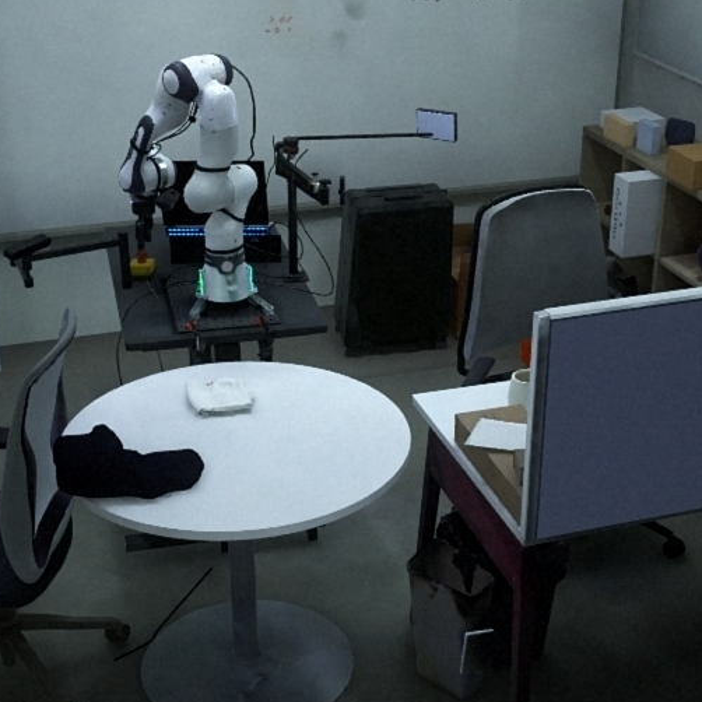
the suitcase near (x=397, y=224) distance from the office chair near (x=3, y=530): 2.63 m
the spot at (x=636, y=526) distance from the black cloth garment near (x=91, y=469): 2.04 m
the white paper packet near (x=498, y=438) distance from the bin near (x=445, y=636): 0.65 m
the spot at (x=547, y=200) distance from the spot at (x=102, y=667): 1.98 m
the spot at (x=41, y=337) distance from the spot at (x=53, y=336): 0.05 m
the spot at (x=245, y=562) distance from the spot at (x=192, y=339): 0.70 m
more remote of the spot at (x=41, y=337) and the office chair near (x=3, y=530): The spot at (x=41, y=337)
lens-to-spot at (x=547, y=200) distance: 4.21 m
